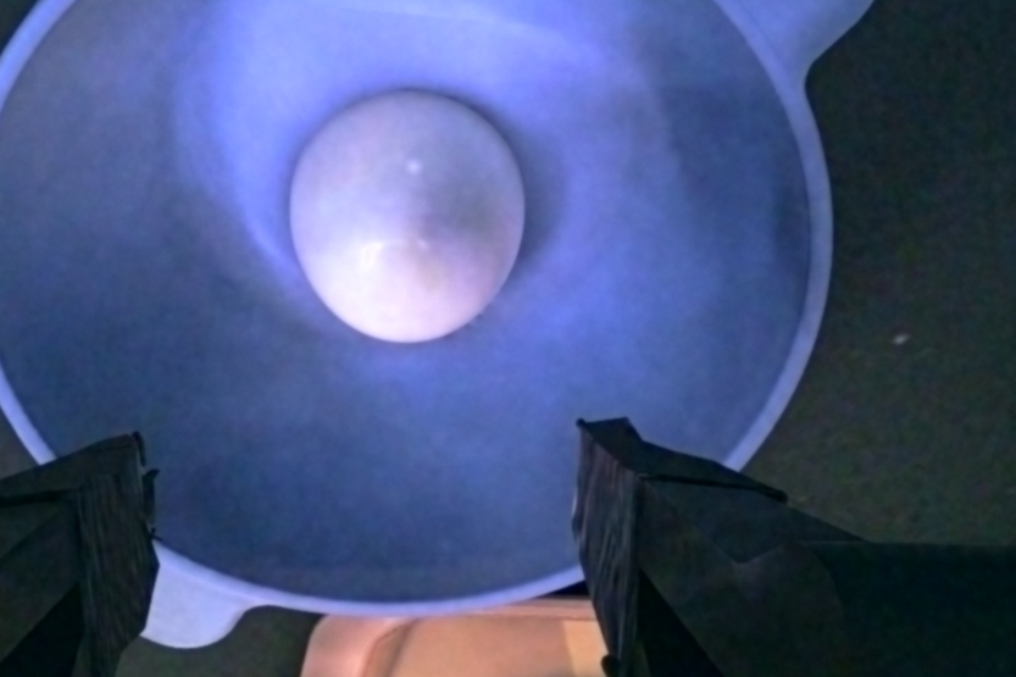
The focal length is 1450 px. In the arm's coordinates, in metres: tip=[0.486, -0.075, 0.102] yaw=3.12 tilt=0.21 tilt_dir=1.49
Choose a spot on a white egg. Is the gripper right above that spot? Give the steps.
White egg: pixel (422, 261)
Where the gripper would land: (378, 259)
Gap right in the image ≈ 0.007 m
Gap up in the image ≈ 0.000 m
Image right, in the arm's axes = (cos(yaw), sin(yaw)) = (cos(3.12), sin(3.12)) = (-1.000, 0.022)
Image up, in the arm's axes = (-sin(yaw), cos(yaw)) = (-0.022, -1.000)
Move = gap right * image right + gap up * image up = 0.007 * (-1.000, 0.022) + 0.000 * (-0.022, -1.000) = (-0.007, 0.000) m
Target = tip + move = (0.486, -0.075) + (-0.007, 0.000) = (0.479, -0.075) m
Length of the move = sqrt((-0.007)^2 + 0.000^2) = 0.007 m
Lined up (within 0.02 m)? 0.007 < 0.02, so yes
